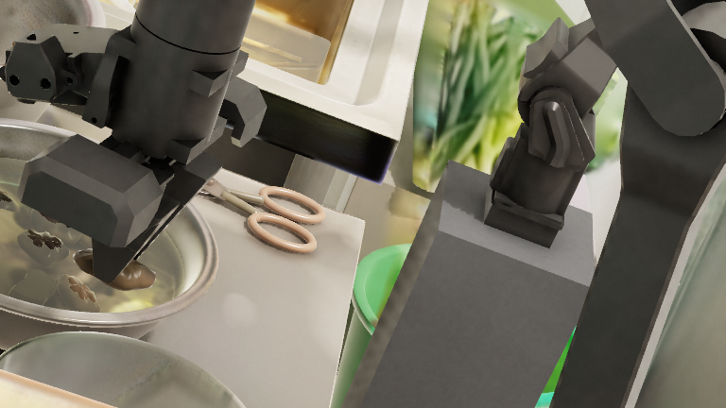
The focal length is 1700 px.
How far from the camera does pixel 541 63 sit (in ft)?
4.516

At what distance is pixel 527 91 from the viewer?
4.546 ft

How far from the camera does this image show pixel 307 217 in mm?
1331

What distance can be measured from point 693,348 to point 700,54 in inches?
67.20

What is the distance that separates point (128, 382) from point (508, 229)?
21.32 inches

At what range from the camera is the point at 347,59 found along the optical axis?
1516 millimetres

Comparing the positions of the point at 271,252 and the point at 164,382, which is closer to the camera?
the point at 164,382

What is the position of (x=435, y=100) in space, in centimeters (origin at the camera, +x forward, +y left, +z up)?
(237.0, -10.1, 14.4)

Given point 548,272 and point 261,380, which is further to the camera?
point 548,272

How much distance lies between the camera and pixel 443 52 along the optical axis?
2.359m

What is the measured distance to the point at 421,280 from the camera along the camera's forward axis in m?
1.434

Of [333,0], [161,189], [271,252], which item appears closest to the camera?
[161,189]

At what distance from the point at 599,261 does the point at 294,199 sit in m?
0.578

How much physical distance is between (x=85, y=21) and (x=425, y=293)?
0.375 m

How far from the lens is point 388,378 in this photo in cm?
148.1

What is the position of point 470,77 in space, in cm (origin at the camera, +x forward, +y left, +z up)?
(236.8, -14.9, 17.6)

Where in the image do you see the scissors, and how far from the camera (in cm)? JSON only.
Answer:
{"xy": [216, 189], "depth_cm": 131.3}

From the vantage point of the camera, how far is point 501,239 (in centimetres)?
143.7
